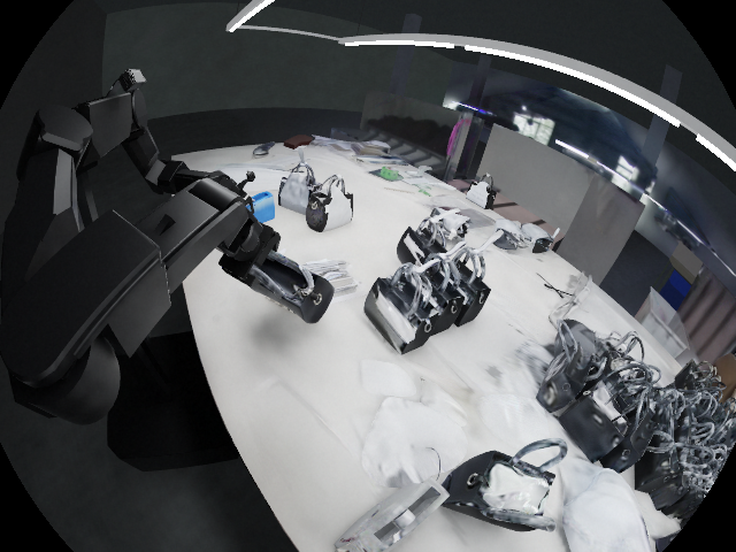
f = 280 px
the surface at column 263, row 234 distance from the black handbag near column 637, row 430:
1092 millimetres
the surface at column 133, row 234 → the stuffed handbag near column 485, row 485 length:
599 millimetres
the black handbag near column 637, row 430 depth from viewpoint:
438 millimetres
measured depth of the surface at column 372, row 250:
1108 millimetres
camera-to-surface at column 301, row 219 distance:
1205 millimetres
farther from lens, the stuffed handbag near column 485, row 485 or the surface at column 266, row 413:
the surface at column 266, row 413
